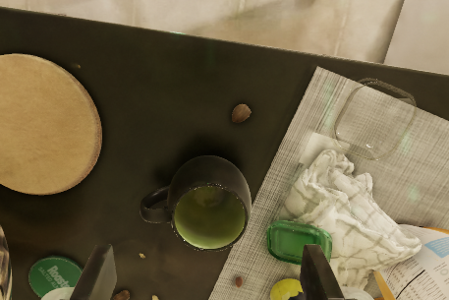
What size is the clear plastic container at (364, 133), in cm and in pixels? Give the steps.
Actual size ≈ 9.1 cm
Edges: (356, 156), (391, 85)
Size in pixels = sqrt((391 - 356)^2 + (156 - 85)^2) = 79 px
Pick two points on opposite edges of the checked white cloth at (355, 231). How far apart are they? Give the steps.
Actual size ≈ 17.6 cm
Edges: (301, 171), (388, 267)
Size in pixels = sqrt((388 - 301)^2 + (267 - 171)^2) = 130 px
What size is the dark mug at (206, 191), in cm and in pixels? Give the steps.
Actual size ≈ 11.3 cm
Edges: (179, 238), (226, 159)
Size in pixels = sqrt((226 - 179)^2 + (238 - 159)^2) = 92 px
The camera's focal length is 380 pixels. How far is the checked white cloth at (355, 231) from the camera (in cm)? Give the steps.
Depth = focal length * actual size / size in pixels = 380 * 17.6 / 130 = 51.4 cm
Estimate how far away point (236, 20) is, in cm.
112.5
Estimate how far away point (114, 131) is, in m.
0.501
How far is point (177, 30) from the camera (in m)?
1.135
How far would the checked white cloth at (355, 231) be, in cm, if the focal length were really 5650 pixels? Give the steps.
Depth = focal length * actual size / size in pixels = 5650 * 17.6 / 130 = 764.9 cm
